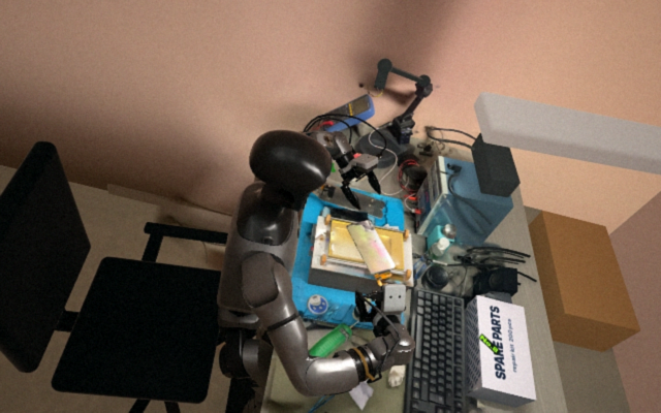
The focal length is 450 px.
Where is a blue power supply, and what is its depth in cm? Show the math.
Location: (470, 230)
Opposite edges: (417, 192), (509, 211)
Span in pixels = √((509 − 417)² + (211 − 192)²) = 94 px
True span ≈ 27.9 cm
Depth = focal length × true span ÷ span in pixels = 450 × 27.9 ÷ 94 = 133.6 cm
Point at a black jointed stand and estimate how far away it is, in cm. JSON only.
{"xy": [405, 129], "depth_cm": 150.2}
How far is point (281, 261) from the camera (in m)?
0.842
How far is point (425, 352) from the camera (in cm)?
110.5
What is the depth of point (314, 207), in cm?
134.4
